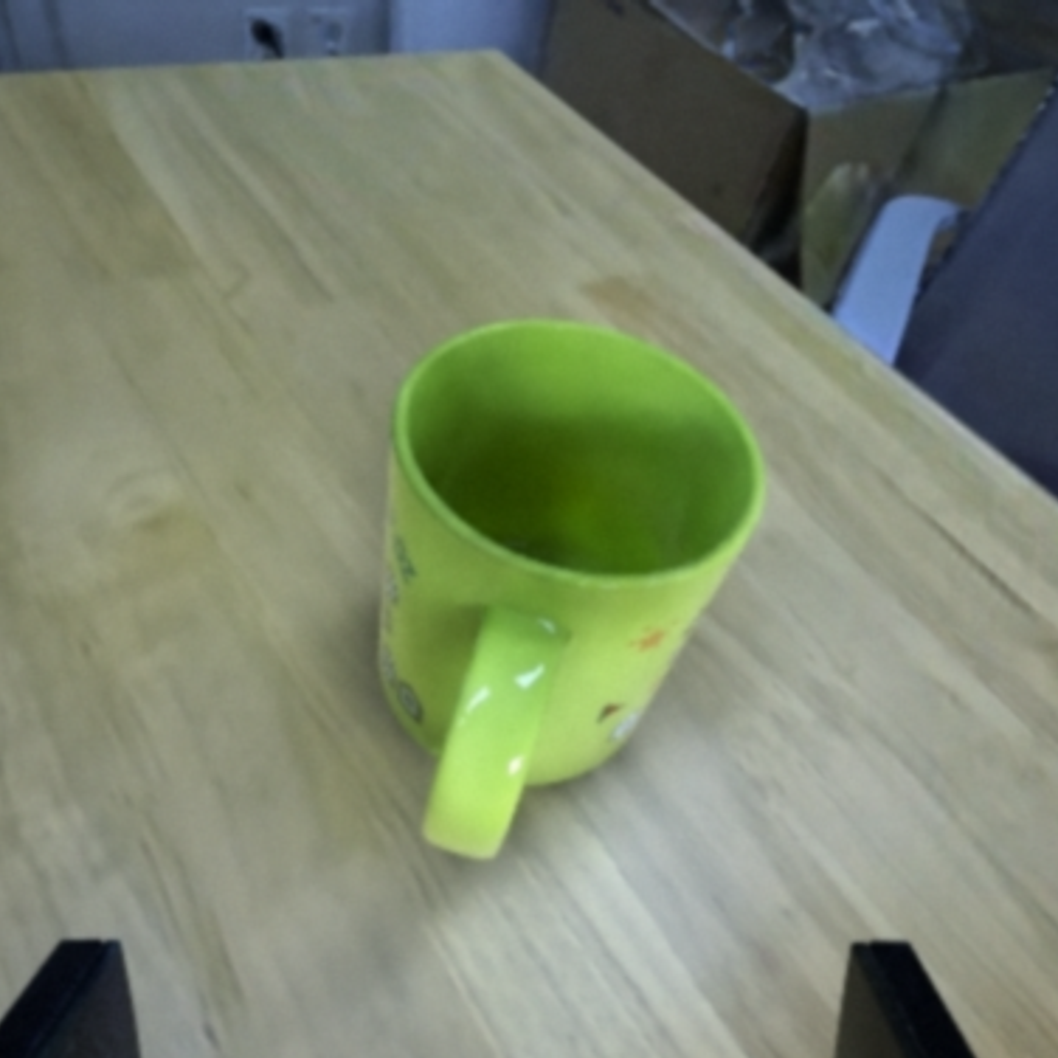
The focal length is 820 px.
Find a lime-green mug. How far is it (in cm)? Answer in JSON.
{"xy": [544, 538], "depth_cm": 27.2}
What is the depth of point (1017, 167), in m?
0.527
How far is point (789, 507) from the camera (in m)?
0.326
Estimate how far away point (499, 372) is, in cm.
21.3
